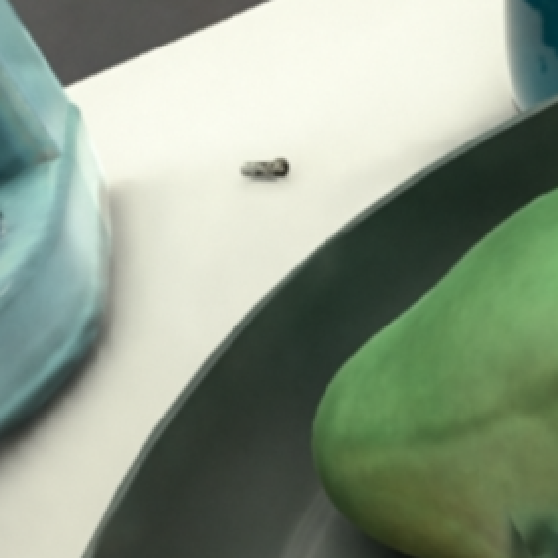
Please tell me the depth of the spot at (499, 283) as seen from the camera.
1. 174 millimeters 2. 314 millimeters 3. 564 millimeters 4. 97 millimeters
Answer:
4
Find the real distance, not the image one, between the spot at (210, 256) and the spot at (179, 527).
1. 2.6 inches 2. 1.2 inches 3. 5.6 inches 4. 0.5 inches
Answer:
3
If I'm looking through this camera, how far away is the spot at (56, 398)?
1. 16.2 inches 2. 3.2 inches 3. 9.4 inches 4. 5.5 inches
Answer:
3
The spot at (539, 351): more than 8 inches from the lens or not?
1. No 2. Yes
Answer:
1
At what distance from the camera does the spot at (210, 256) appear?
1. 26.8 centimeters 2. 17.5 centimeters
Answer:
1
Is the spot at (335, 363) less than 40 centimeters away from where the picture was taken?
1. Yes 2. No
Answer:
1
